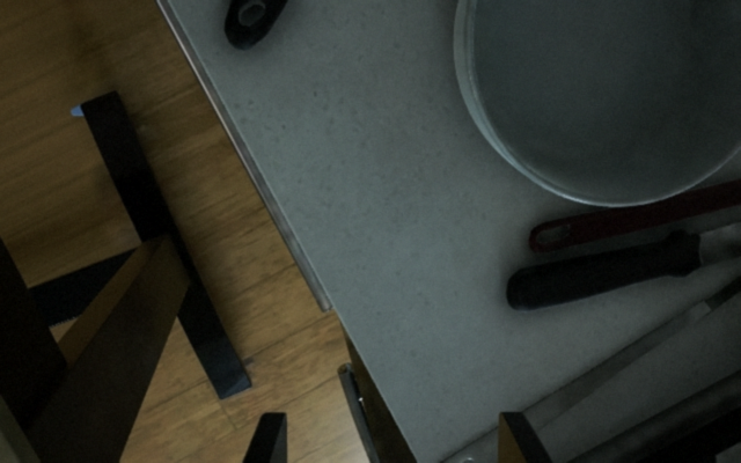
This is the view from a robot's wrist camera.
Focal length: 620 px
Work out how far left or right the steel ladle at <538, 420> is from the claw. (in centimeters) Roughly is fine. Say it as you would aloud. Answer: Eleven centimetres right.
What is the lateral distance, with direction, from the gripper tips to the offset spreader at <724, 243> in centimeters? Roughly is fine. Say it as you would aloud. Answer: Twenty-three centimetres right.
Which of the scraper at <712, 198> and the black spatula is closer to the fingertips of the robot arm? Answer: The black spatula.
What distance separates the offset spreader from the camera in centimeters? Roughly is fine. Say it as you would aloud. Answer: Forty-one centimetres.
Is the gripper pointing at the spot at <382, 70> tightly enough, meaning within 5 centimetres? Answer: No.
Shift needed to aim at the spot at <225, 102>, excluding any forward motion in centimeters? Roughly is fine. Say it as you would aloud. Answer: Nine centimetres left, ten centimetres up.
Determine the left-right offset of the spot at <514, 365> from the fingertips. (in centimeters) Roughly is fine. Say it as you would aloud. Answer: Nine centimetres right.
